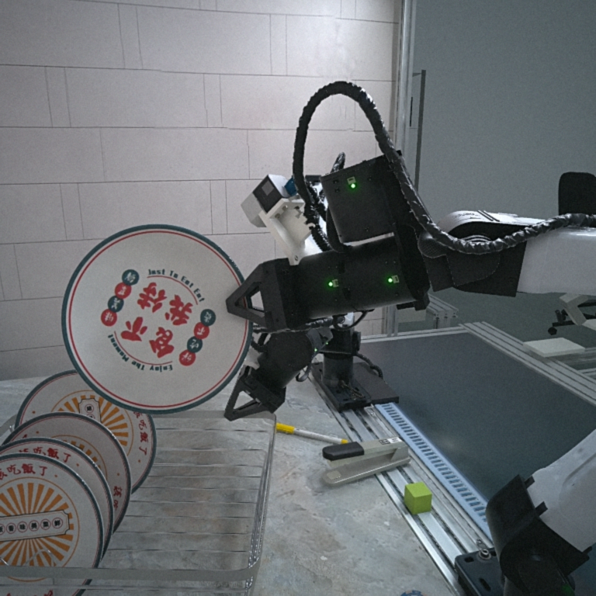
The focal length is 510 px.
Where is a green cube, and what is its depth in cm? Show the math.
Pixel: (422, 495)
Opposite edges: (415, 483), (420, 512)
Size in pixels = sqrt((420 - 415)^2 + (512 - 483)^2) = 29 px
Physical size ≈ 4.0 cm
Distance = focal length * physical size / size in pixels = 510 * 4.0 / 29 = 70.3 cm
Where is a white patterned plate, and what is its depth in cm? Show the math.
Pixel: (136, 299)
Opposite edges: (137, 225), (174, 413)
Size in pixels = sqrt((174 - 137)^2 + (413 - 225)^2) = 192 px
Physical size ≈ 20.1 cm
Distance = focal length * physical size / size in pixels = 510 * 20.1 / 192 = 53.4 cm
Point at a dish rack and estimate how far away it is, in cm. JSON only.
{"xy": [192, 574], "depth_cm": 49.1}
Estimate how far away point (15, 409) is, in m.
1.027
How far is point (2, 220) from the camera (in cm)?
113.2
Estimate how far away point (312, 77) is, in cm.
123.3
